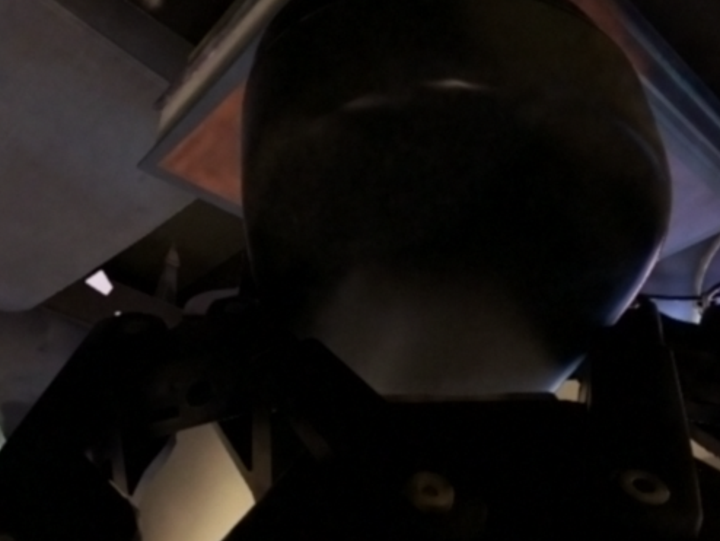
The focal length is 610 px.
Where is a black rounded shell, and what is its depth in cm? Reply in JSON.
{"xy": [515, 181], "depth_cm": 8.3}
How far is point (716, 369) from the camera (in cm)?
11.5
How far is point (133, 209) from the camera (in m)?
0.80
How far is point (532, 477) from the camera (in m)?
0.08
